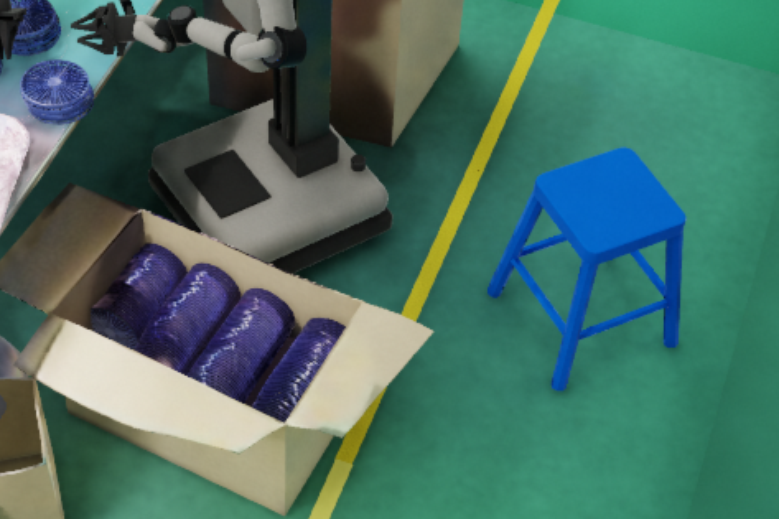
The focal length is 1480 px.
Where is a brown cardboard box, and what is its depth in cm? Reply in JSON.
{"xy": [99, 392], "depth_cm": 320.4}
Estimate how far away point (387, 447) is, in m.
3.61
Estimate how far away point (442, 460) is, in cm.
359.9
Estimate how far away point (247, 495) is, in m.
3.49
